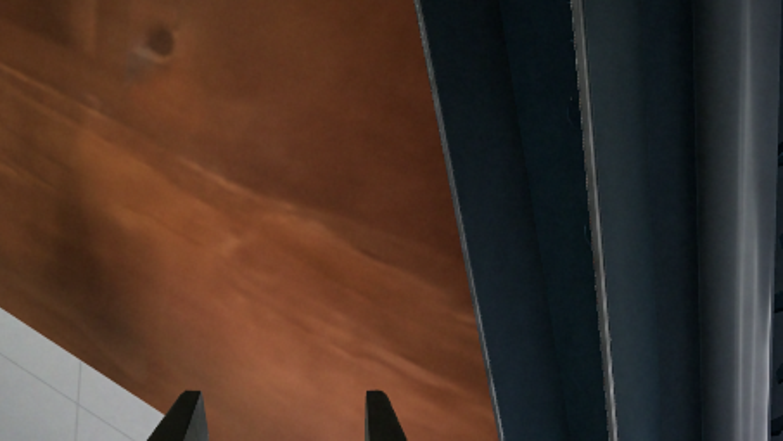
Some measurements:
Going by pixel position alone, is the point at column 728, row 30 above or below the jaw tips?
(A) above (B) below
A
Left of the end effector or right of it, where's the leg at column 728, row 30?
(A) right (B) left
A
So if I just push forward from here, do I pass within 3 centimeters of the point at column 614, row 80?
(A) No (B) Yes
A
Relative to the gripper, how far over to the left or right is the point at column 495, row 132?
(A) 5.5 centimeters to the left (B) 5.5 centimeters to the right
B
